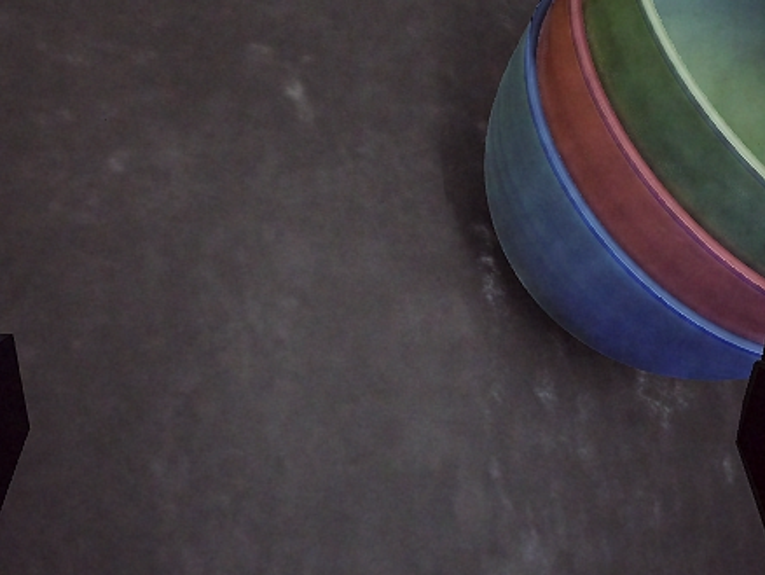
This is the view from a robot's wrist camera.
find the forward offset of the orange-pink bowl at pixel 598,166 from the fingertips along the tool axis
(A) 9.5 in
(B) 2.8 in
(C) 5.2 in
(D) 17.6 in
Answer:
C
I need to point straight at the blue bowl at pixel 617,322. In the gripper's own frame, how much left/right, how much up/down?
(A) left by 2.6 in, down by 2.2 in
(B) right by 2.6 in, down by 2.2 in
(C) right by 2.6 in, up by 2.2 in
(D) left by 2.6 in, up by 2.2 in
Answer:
B
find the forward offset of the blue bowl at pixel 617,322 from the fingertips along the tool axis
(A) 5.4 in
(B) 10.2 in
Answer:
A
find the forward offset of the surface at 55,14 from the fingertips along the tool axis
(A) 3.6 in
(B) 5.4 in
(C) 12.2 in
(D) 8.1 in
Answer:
D
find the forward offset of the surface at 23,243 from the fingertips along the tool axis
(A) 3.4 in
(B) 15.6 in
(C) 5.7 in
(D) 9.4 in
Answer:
C
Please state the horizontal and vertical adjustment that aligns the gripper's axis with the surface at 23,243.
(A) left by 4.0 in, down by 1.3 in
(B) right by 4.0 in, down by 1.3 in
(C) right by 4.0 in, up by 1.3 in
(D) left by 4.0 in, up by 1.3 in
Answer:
A
